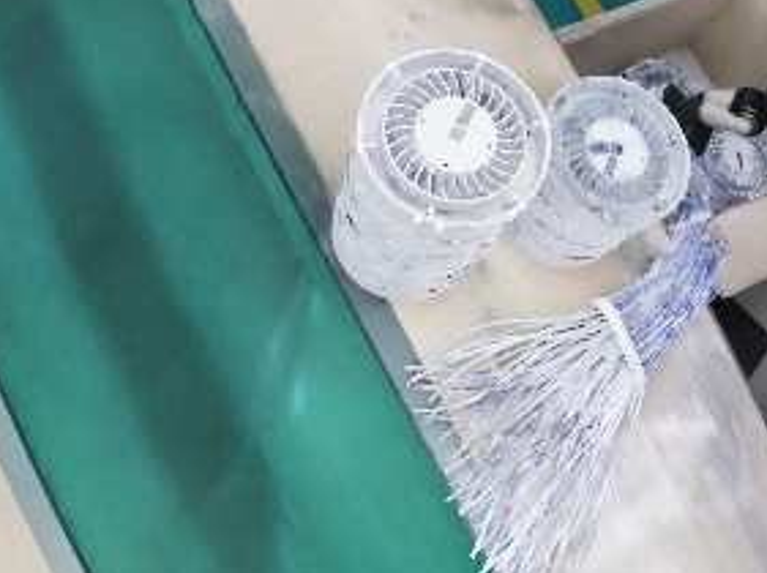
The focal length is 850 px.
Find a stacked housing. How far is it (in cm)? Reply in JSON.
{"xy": [399, 91], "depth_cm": 66.4}
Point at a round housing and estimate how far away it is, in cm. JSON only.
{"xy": [653, 154], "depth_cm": 79.9}
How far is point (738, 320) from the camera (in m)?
1.513
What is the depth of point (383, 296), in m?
0.896
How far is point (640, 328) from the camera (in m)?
0.934
